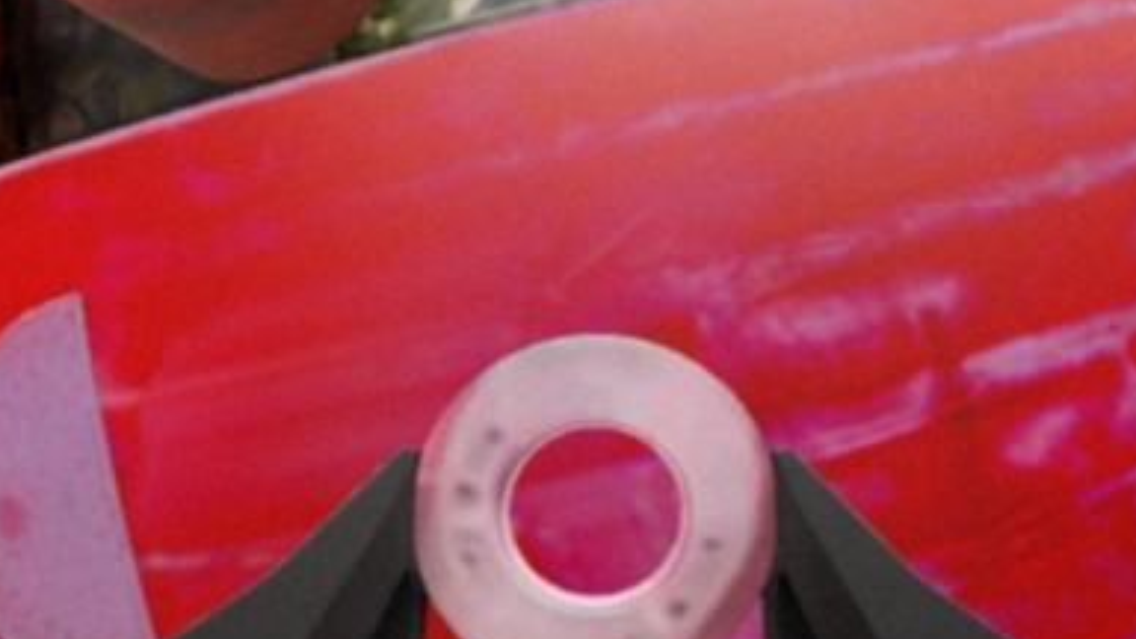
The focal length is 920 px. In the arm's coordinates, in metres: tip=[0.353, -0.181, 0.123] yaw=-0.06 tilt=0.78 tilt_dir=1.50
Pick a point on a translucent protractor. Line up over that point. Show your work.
Translucent protractor: pixel (45, 454)
Spot straight below the gripper: (592, 481)
Gap right in the picture ≈ -0.134 m
Gap up in the picture ≈ -0.002 m
Picture right, in the arm's axes = (cos(yaw), sin(yaw)) = (cos(-0.06), sin(-0.06)) = (0.998, -0.060)
Picture up, in the arm's axes = (-sin(yaw), cos(yaw)) = (0.060, 0.998)
Move = gap right * picture right + gap up * picture up = -0.134 * (0.998, -0.060) + (-0.002) * (0.060, 0.998) = (-0.134, 0.006) m
Goal = tip + move = (0.353, -0.181) + (-0.134, 0.006) = (0.219, -0.175) m
Distance to move = sqrt((-0.134)^2 + 0.006^2) = 0.134 m
Lined up to begin with (within 0.02 m)? 0.134 >= 0.02, so no
